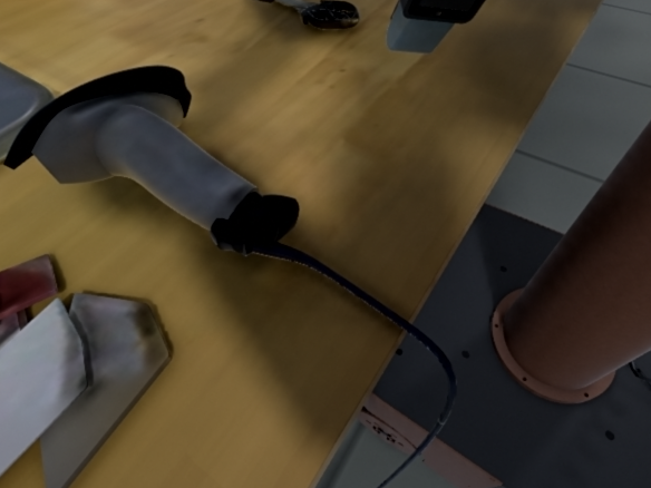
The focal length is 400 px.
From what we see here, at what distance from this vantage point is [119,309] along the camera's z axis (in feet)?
0.753

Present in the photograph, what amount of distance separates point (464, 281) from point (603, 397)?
0.265m

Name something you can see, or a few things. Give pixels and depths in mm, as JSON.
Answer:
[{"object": "handheld scanner", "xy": [173, 169], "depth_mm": 218}]

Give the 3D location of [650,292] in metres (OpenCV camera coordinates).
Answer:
(0.311, 0.042, 0.384)

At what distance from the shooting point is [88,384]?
208 millimetres

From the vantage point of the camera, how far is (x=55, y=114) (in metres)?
0.230

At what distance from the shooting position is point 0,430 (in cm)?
19.4

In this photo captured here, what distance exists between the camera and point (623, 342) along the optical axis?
46.3 cm

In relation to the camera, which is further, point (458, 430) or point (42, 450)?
point (458, 430)

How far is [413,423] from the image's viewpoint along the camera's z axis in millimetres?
624

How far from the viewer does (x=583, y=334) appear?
0.490m

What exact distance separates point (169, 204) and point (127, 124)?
0.183 feet

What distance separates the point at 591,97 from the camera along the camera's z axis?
1.433 meters

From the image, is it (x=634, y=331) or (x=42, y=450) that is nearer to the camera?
(x=42, y=450)

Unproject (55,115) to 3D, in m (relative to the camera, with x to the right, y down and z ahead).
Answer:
(-0.158, -0.078, 0.230)

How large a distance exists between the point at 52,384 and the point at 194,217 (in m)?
0.104

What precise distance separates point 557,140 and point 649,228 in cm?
114.8

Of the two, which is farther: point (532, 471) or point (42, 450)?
point (532, 471)
